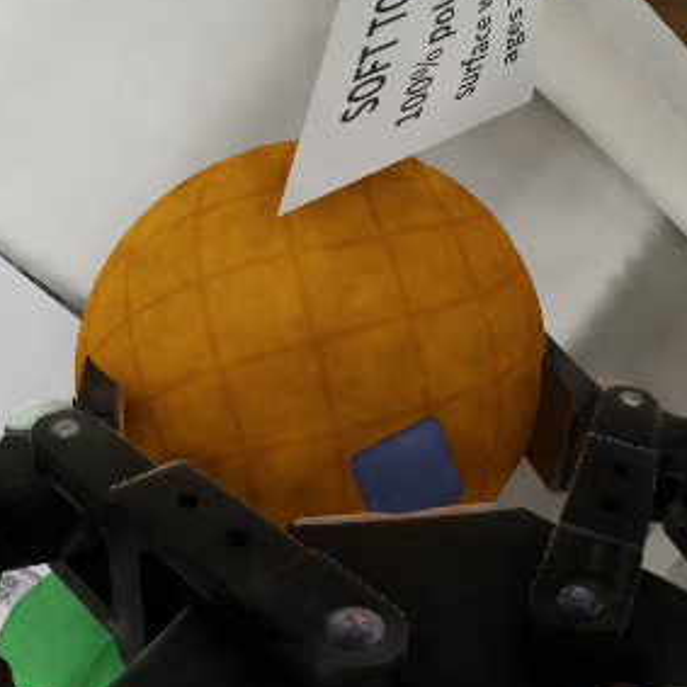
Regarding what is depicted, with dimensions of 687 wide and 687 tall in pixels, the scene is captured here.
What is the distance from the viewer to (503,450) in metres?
0.145

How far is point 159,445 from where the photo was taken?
12.8 cm

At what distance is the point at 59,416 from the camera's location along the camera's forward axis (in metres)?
0.113

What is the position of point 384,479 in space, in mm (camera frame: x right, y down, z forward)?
(7, 22, 126)

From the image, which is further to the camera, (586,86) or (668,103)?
(586,86)

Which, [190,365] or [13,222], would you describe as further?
[13,222]

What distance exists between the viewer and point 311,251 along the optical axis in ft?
0.405

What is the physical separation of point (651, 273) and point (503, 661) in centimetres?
25.3

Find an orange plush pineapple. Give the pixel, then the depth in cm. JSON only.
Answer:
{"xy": [413, 353], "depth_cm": 12.5}

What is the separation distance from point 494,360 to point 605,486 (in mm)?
37

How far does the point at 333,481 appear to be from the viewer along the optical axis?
0.414 ft

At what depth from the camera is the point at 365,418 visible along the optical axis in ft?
0.405

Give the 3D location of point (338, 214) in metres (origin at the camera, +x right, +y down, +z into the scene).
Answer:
(-0.001, -0.021, 0.127)

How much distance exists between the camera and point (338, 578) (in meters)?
0.083

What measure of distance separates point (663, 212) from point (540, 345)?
0.174 metres

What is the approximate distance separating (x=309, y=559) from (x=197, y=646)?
15mm

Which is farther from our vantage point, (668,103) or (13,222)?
(13,222)

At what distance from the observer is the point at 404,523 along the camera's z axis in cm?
10.3
